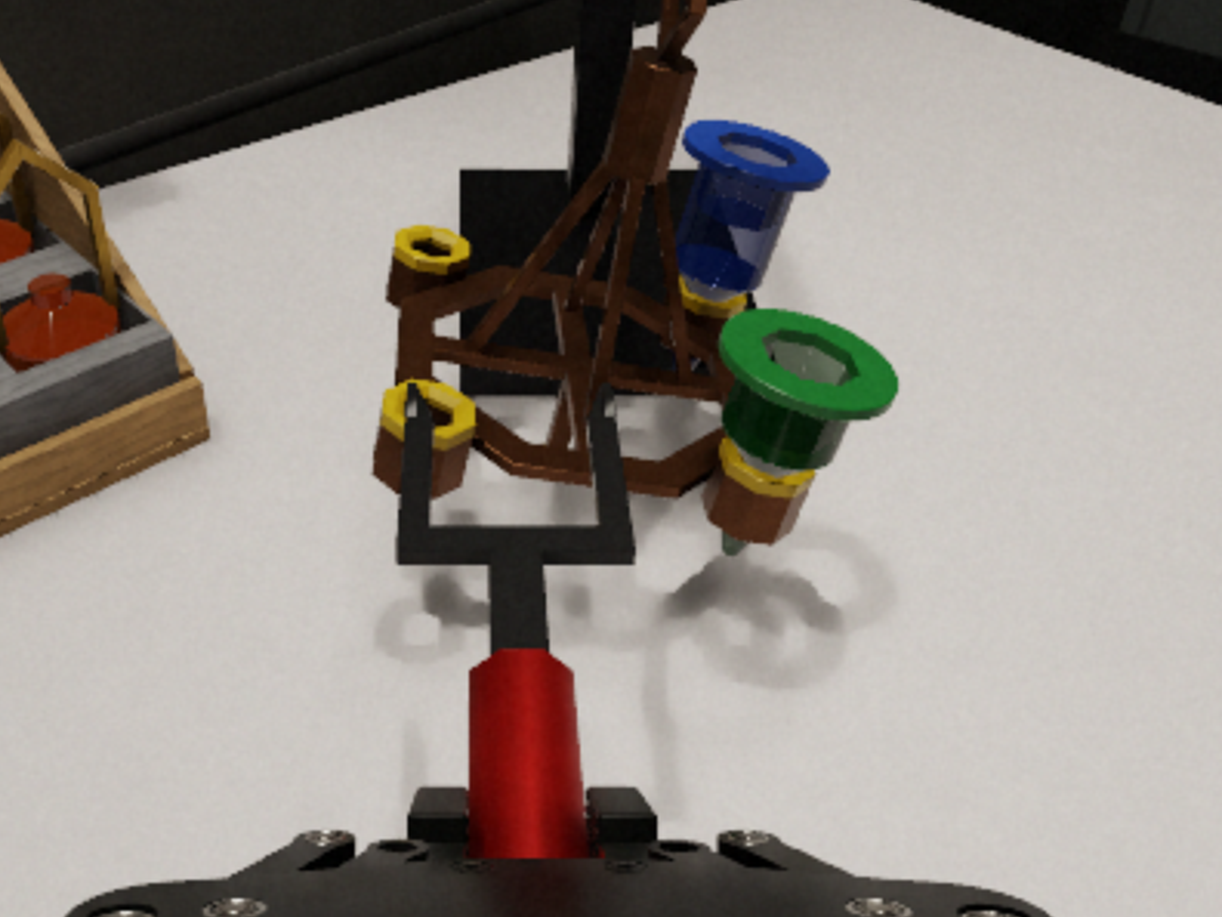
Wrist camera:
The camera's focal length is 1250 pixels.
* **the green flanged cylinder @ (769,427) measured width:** 40 mm
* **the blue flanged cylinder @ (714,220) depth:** 368 mm
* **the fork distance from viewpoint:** 188 mm
